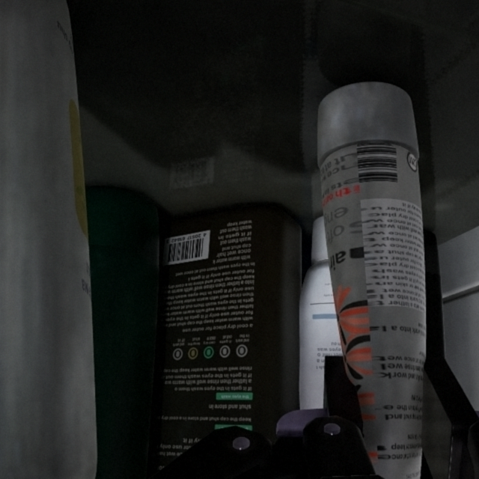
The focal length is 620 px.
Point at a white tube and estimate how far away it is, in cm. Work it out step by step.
Position in the image: (360, 257)
Edge pixels: (336, 315), (425, 308)
Size in pixels = √((425 − 336)² + (315 − 308)²) = 89 px
True size ≈ 2.4 cm
Depth = focal length × true size / size in pixels = 620 × 2.4 / 89 = 16.7 cm
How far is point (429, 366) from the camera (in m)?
0.163
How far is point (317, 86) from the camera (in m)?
0.192
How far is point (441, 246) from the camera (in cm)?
33.5
